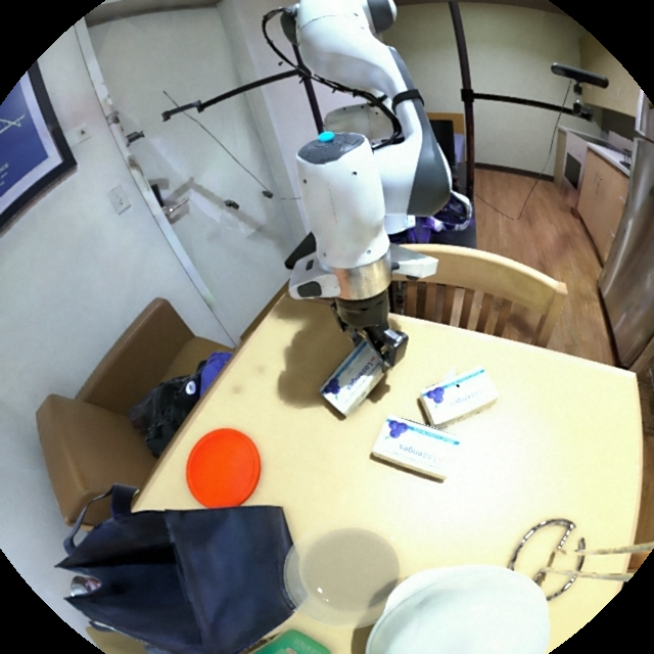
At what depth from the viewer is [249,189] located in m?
1.507

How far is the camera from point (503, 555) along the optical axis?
225 mm

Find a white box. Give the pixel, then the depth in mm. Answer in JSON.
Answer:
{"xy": [355, 376], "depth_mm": 443}

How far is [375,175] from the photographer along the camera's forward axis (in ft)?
0.760

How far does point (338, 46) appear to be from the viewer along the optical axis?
0.216 m

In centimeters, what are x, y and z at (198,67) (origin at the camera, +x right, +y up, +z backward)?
(-68.9, 139.1, -86.5)

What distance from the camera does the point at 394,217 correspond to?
2.425 feet

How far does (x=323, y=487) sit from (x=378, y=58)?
0.609m

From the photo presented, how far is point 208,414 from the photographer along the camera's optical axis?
19.83 inches

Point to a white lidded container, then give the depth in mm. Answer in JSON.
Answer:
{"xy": [393, 596], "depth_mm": 185}

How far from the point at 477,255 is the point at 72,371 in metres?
1.411

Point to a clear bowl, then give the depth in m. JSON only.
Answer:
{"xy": [340, 584], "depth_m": 0.255}

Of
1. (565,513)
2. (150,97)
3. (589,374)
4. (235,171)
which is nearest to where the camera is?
(565,513)

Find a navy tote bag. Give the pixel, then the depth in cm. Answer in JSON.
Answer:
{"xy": [204, 581], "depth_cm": 13.9}

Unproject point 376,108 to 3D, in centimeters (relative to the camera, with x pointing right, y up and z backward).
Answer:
(11.9, 52.2, -49.7)

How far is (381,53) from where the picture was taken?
216 mm

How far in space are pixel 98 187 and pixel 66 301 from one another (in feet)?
1.498

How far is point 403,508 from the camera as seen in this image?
0.320 metres

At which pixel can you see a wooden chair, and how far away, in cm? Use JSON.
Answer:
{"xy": [475, 268], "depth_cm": 50.0}

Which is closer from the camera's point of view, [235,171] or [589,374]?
[589,374]

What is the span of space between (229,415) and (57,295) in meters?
0.884

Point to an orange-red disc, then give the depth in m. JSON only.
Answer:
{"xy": [228, 458], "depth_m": 0.422}

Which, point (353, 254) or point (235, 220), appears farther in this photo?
point (235, 220)
